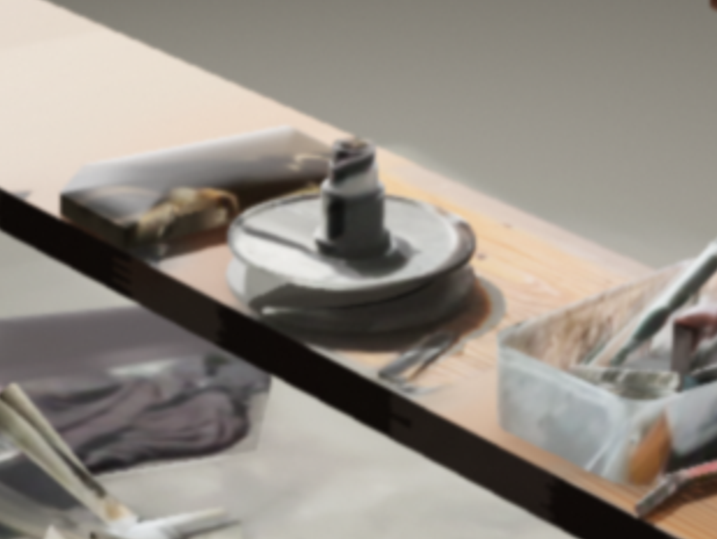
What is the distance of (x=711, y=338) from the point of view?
69.91 inches

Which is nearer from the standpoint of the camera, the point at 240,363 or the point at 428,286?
the point at 428,286

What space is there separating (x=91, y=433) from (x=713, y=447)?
56.46 inches

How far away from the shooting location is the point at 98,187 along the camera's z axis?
200.9 cm

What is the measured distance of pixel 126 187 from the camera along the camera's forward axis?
6.577 feet

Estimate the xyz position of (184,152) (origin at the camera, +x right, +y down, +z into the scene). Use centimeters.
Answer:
(-11.2, -7.5, 206.8)

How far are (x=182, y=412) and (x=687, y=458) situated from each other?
4.793 feet

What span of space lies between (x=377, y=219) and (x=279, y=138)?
0.675 ft

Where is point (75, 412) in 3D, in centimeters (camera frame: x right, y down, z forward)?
(-27.3, 13.8, 310.1)

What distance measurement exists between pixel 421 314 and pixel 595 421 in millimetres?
221

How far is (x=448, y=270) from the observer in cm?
187.8

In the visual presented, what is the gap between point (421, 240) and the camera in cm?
193.0

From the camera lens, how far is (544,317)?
1.759 m

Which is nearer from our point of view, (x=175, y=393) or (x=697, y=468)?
(x=697, y=468)

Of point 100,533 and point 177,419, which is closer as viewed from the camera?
point 100,533

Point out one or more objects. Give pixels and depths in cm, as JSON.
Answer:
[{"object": "round steel pulley", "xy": [291, 277], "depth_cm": 186.0}]

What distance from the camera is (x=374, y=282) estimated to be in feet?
6.085

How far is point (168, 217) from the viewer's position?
6.494ft
